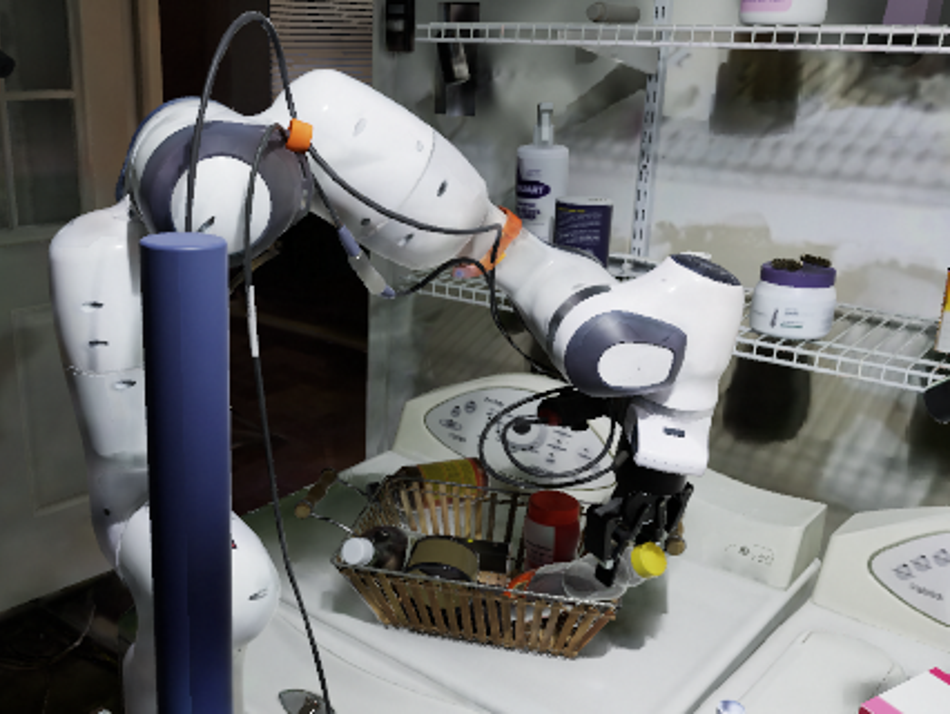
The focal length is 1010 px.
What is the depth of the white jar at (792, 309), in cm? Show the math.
Physical span ≈ 6.5 cm
Opposite edges: (790, 339), (794, 287)
Apparent span = sqrt((794 - 790)^2 + (339 - 287)^2) = 52 px
Distance from the camera = focal length * physical span / apparent span = 1010 * 6.5 / 52 = 126.2 cm
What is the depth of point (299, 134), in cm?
71.3
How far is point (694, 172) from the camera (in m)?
1.619
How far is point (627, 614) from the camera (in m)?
1.245
